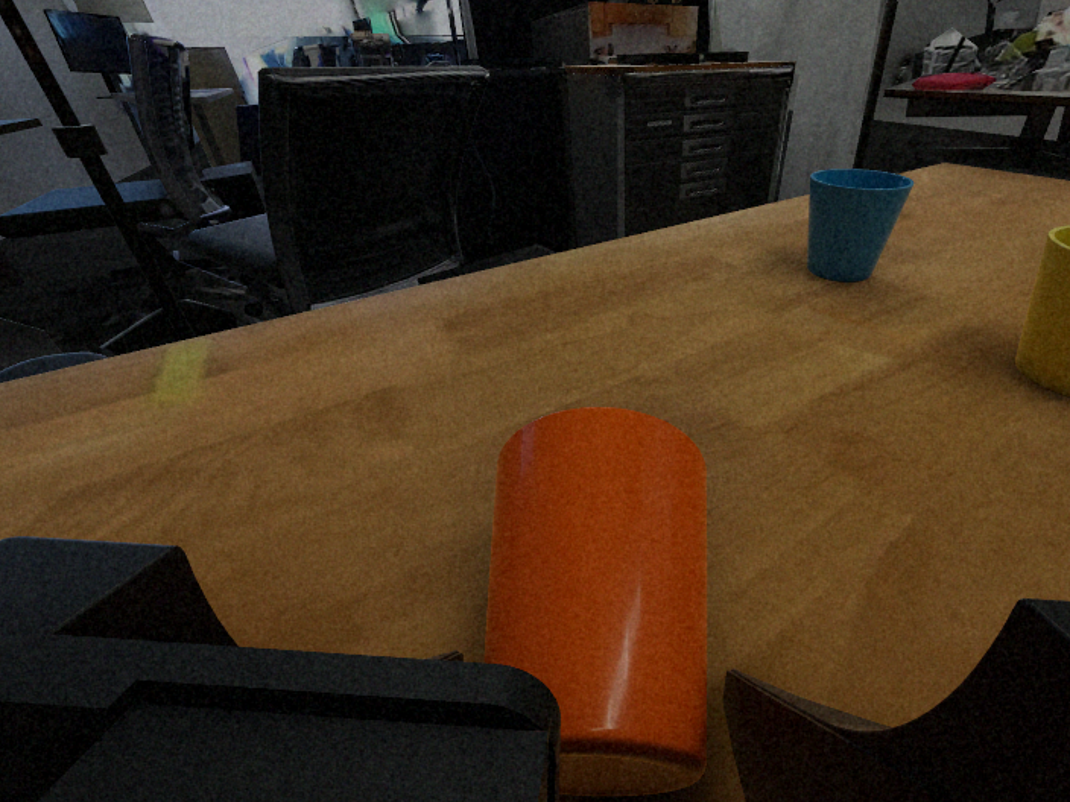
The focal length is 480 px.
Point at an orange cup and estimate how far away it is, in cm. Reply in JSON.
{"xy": [593, 515], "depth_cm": 13.0}
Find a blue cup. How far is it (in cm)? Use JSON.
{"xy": [848, 196], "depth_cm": 37.4}
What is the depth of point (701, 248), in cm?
49.9
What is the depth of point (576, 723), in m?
0.100
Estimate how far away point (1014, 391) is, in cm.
28.1
